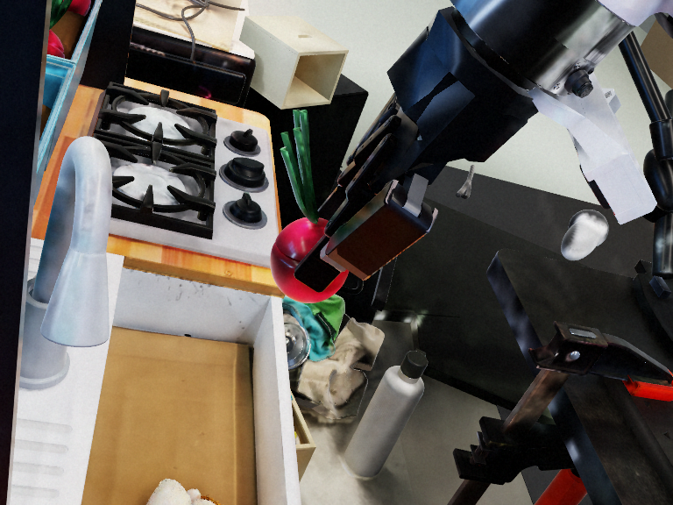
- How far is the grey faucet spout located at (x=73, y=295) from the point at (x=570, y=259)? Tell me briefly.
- Estimated: 104.5 cm.
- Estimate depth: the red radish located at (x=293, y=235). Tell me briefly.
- Around 47.2 cm.
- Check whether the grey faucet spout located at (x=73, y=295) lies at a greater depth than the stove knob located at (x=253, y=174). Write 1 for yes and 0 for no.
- 0
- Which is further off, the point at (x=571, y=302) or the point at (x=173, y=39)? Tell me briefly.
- That would be the point at (x=173, y=39).
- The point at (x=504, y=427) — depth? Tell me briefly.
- The camera is 51.4 cm from the point at (x=504, y=427).
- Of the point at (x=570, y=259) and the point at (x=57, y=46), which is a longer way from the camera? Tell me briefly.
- The point at (x=570, y=259) is the farther one.
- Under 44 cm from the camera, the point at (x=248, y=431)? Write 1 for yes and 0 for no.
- 0
